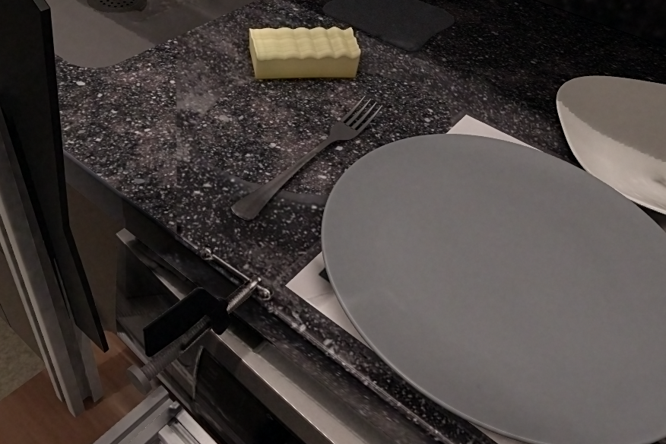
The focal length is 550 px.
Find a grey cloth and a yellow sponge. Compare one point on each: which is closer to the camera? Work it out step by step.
Grey cloth: pixel (372, 4), depth ≈ 68.8 cm
Yellow sponge: pixel (322, 62), depth ≈ 54.6 cm
Depths: 54.6 < 68.8
Answer: yellow sponge
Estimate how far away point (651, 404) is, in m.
0.315
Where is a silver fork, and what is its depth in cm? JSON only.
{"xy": [256, 204], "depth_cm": 42.0}
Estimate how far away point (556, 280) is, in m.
0.387
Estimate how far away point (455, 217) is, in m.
0.423
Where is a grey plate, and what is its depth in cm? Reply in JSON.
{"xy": [544, 253], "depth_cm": 40.4}
